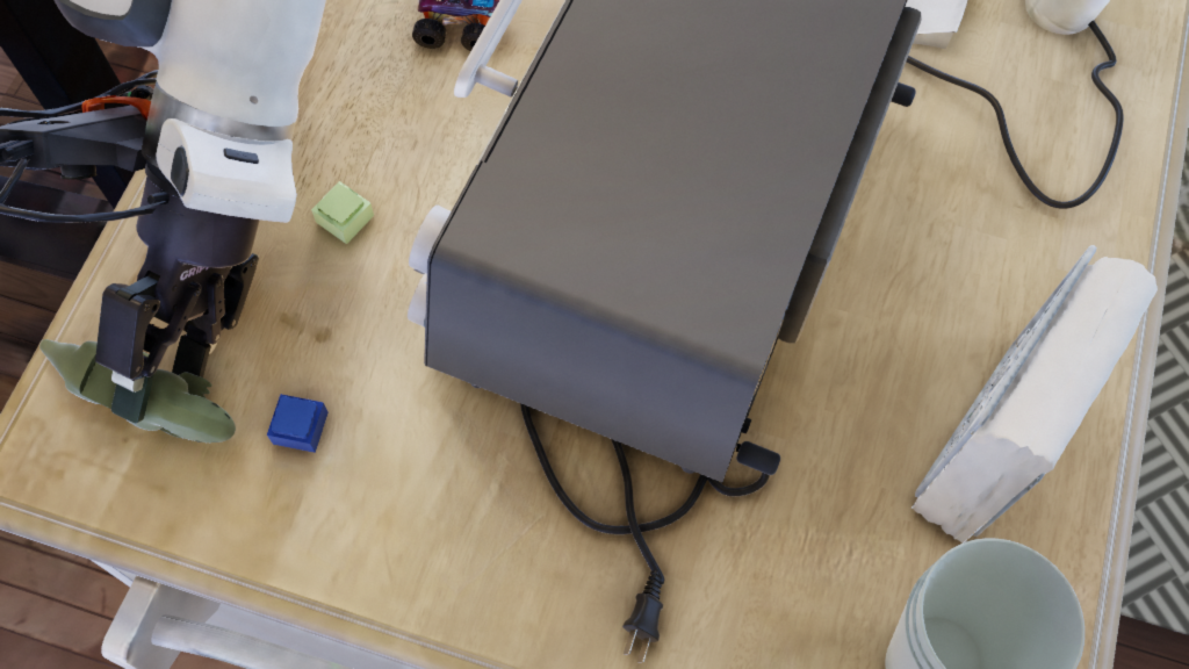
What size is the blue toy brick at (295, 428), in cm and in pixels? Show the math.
Real size ≈ 3.6 cm
Opposite edges: (292, 448), (302, 398)
Apparent size = √((302 - 292)² + (448 - 398)²) = 51 px
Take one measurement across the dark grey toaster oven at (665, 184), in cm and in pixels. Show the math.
Real size ≈ 21.7 cm
Opposite edges: (501, 118), (833, 251)
Apparent size = √((833 - 501)² + (251 - 118)²) = 358 px
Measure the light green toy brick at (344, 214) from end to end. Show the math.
Real size ≈ 3.7 cm
Opposite edges: (325, 195), (360, 229)
Apparent size = √((360 - 325)² + (229 - 195)²) = 49 px
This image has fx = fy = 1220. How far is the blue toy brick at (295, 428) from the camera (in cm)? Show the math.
Depth = focal length × real size / apparent size = 1220 × 3.6 / 51 = 86.1 cm
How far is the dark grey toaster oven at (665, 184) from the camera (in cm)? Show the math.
Depth = focal length × real size / apparent size = 1220 × 21.7 / 358 = 73.9 cm
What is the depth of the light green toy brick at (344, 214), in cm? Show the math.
Depth = focal length × real size / apparent size = 1220 × 3.7 / 49 = 92.1 cm
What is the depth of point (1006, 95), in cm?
100.1
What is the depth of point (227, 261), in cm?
78.4
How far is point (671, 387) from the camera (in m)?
0.725
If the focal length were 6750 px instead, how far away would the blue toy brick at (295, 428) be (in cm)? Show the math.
Depth = focal length × real size / apparent size = 6750 × 3.6 / 51 = 476.5 cm
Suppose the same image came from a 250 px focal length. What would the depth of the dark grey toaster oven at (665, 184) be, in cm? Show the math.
Depth = focal length × real size / apparent size = 250 × 21.7 / 358 = 15.2 cm
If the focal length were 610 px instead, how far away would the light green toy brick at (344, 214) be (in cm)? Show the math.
Depth = focal length × real size / apparent size = 610 × 3.7 / 49 = 46.1 cm
